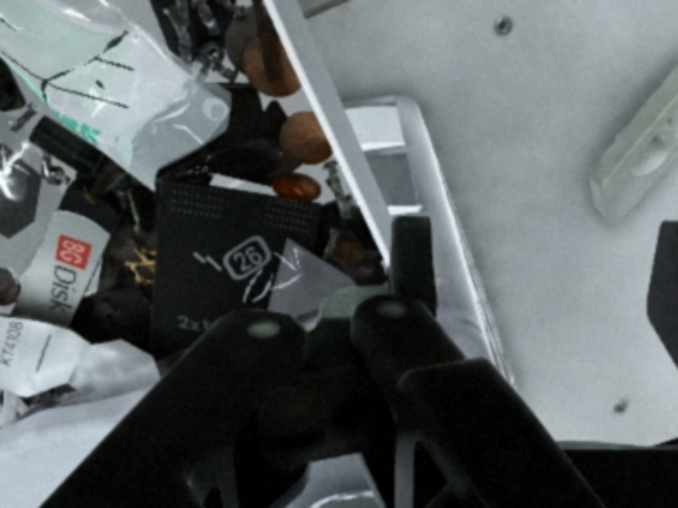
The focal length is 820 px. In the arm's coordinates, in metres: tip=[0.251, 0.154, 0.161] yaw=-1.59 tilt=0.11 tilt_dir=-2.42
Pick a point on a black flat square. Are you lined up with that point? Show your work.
Black flat square: pixel (223, 239)
Spot straight below the gripper: (427, 18)
Offset right in the picture: about -0.072 m
Offset up in the picture: about -0.030 m
Picture right, in the arm's axes = (cos(yaw), sin(yaw)) = (cos(-1.59), sin(-1.59)) = (-0.019, -1.000)
Picture up, in the arm's axes = (-sin(yaw), cos(yaw)) = (1.000, -0.019)
Move = offset right * picture right + offset up * picture up = -0.072 * (-0.019, -1.000) + (-0.030) * (1.000, -0.019) = (-0.029, 0.073) m
Target = tip + move = (0.251, 0.154) + (-0.029, 0.073) = (0.222, 0.227) m
Length of the move = sqrt((-0.029)^2 + 0.073^2) = 0.079 m
Lined up (within 0.02 m)? 0.079 >= 0.02, so no
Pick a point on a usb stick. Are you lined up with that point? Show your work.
Usb stick: pixel (67, 277)
Spot straight below the gripper: (427, 18)
Offset right in the picture: about -0.120 m
Offset up in the picture: about -0.043 m
Picture right, in the arm's axes = (cos(yaw), sin(yaw)) = (cos(-1.59), sin(-1.59)) = (-0.019, -1.000)
Picture up, in the arm's axes = (-sin(yaw), cos(yaw)) = (1.000, -0.019)
Move = offset right * picture right + offset up * picture up = -0.120 * (-0.019, -1.000) + (-0.043) * (1.000, -0.019) = (-0.041, 0.121) m
Target = tip + move = (0.251, 0.154) + (-0.041, 0.121) = (0.210, 0.275) m
Length of the move = sqrt((-0.041)^2 + 0.121^2) = 0.128 m
Lined up (within 0.02 m)? 0.128 >= 0.02, so no
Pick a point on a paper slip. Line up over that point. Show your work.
Paper slip: pixel (23, 371)
Spot straight below the gripper: (427, 18)
Offset right in the picture: about -0.132 m
Offset up in the picture: about -0.064 m
Picture right, in the arm's axes = (cos(yaw), sin(yaw)) = (cos(-1.59), sin(-1.59)) = (-0.019, -1.000)
Picture up, in the arm's axes = (-sin(yaw), cos(yaw)) = (1.000, -0.019)
Move = offset right * picture right + offset up * picture up = -0.132 * (-0.019, -1.000) + (-0.064) * (1.000, -0.019) = (-0.061, 0.133) m
Target = tip + move = (0.251, 0.154) + (-0.061, 0.133) = (0.190, 0.287) m
Length of the move = sqrt((-0.061)^2 + 0.133^2) = 0.146 m
Already lined up (within 0.02 m)? 0.146 >= 0.02, so no
